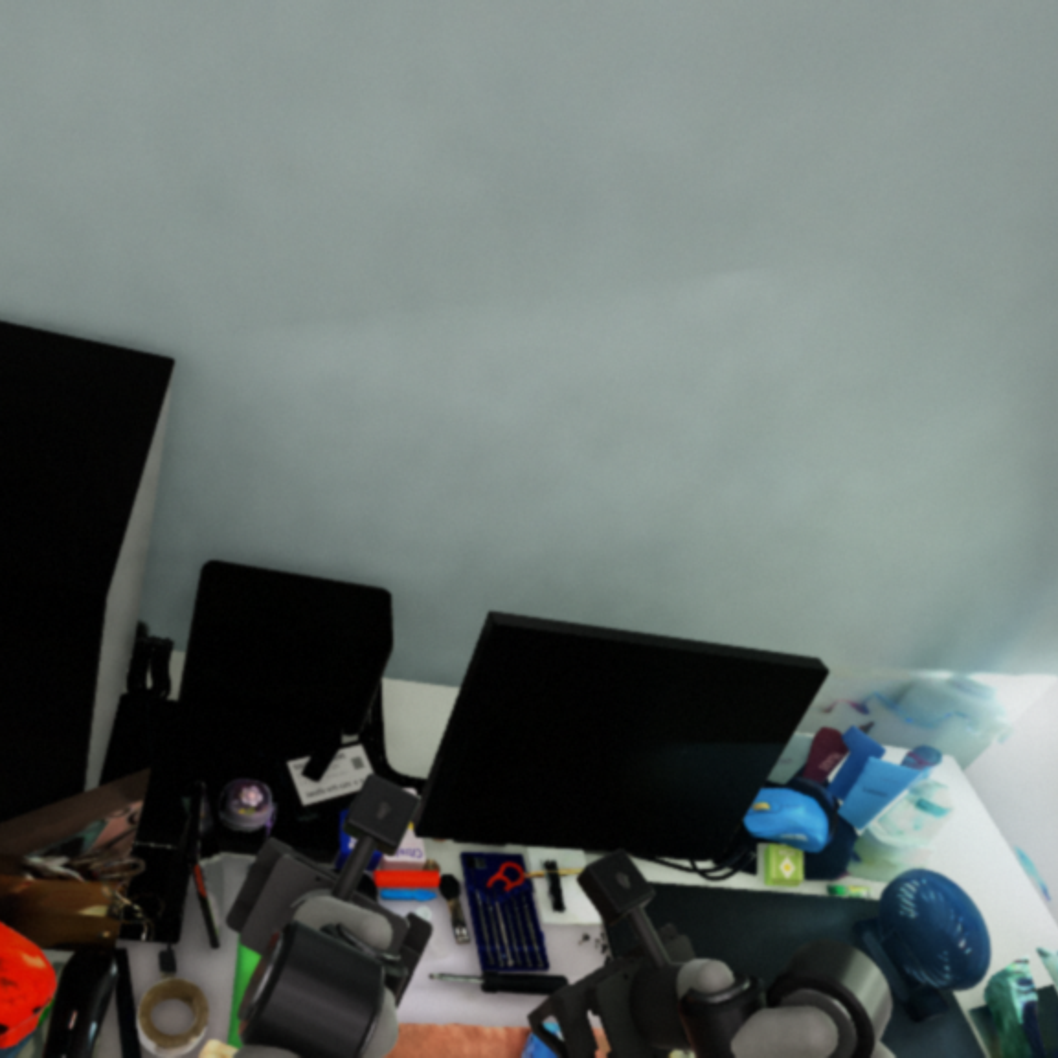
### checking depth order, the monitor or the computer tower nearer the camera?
computer tower

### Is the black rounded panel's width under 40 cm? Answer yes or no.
yes

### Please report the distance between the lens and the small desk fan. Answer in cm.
96.0

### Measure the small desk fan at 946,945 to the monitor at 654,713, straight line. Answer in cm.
40.7

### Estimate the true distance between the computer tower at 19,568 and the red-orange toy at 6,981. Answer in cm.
32.0

